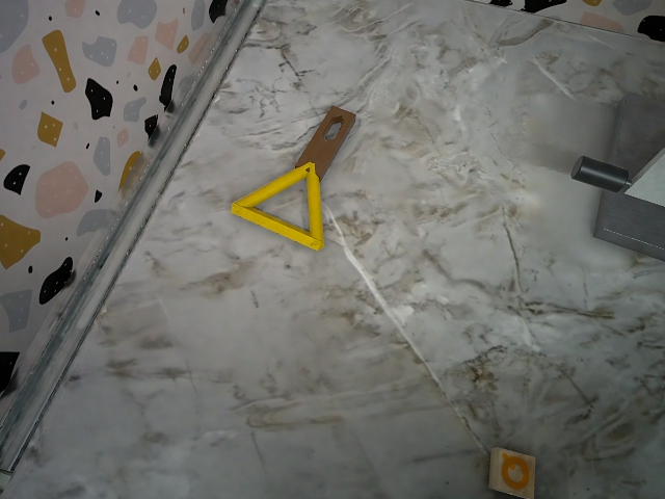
**Question:** Find the distance between the small wooden block located at [511, 471] and the camera. In inches, please. Answer in a sentence.
**Answer:** The small wooden block located at [511, 471] sits about 13.6 inches away.

**Question:** Tell me the distance from the camera to the spot at pixel [663, 60]. In inches, please. Tell me briefly.
**Answer:** Estimated at 21.5 inches.

**Question:** Quick one: the spot at pixel [606, 246] or the spot at pixel [233, 464], which is farther out from the camera? Tell me briefly.
**Answer:** Looks like the spot at pixel [606, 246].

**Question:** In terms of distance from the camera, by what margin does the spot at pixel [409, 115] exceed the spot at pixel [347, 308] in inches? Tell me briefly.
**Answer:** 3.6 inches, approximately.

**Question:** Which of these is closer to the viewer: the spot at pixel [167, 107] or the spot at pixel [26, 141]? Answer in a sentence.
**Answer:** It looks like the spot at pixel [26, 141] is nearer.

**Question:** Now find how far the spot at pixel [233, 464] is from the small wooden block located at [511, 471]. In inches, please. Answer in a sentence.
**Answer:** The distance is about 8.2 inches.

